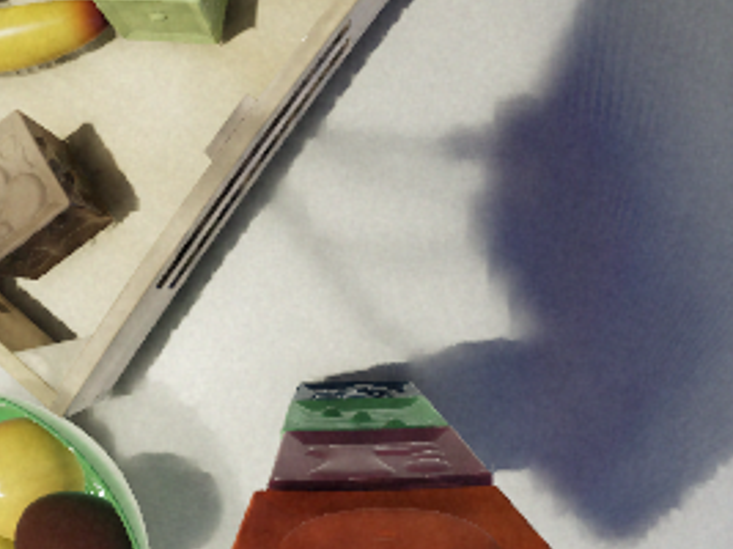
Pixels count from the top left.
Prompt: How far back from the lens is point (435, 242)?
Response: Maybe 305 mm.

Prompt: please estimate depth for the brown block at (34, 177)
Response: 243 mm or so.

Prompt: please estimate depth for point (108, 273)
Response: 294 mm or so.

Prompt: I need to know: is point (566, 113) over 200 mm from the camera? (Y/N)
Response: Y.

